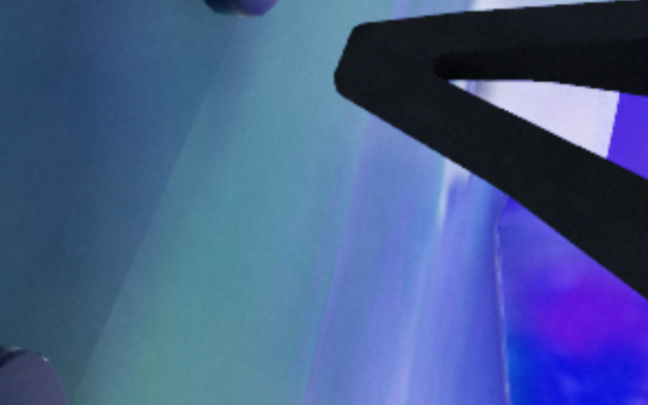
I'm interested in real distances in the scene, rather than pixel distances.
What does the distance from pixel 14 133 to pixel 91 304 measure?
0.144 feet

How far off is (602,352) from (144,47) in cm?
32.1

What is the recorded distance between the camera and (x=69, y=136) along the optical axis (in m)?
0.361

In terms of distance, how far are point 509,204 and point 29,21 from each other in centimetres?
34.0

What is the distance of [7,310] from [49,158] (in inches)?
0.84

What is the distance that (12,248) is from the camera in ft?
1.133

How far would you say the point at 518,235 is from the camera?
2.178 feet

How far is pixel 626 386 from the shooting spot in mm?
695

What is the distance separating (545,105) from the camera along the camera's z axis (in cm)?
61.6

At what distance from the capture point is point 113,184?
14.99 inches

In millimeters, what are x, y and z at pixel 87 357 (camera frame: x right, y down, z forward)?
(-33, 21, 379)

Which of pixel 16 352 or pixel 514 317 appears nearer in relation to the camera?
pixel 16 352

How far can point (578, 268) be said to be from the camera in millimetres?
666

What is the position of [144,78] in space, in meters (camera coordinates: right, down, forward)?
(-0.025, -0.017, 0.388)

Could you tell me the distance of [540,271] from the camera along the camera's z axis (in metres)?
0.671

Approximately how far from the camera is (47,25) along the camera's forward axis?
1.140ft

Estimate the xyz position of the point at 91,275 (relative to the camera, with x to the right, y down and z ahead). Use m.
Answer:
(-0.032, 0.010, 0.377)

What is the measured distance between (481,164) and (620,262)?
0.087ft

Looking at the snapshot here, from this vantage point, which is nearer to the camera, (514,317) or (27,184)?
(27,184)

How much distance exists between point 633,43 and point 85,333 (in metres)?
0.113
